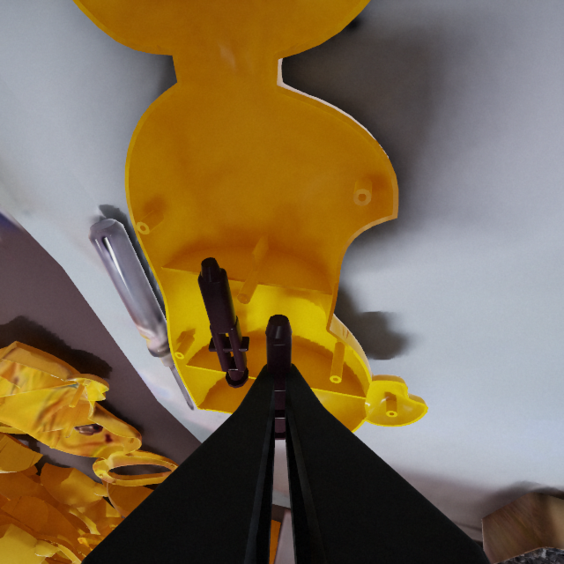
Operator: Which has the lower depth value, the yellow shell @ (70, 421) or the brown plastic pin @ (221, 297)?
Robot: The brown plastic pin.
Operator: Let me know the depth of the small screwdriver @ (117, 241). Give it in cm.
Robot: 13.1 centimetres.
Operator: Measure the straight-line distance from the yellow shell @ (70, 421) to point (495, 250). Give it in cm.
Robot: 31.4 centimetres.
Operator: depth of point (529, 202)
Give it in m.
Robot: 0.093 metres.
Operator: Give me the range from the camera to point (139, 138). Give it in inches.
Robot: 3.3 inches.
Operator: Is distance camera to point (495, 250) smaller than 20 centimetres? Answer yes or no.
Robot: Yes.
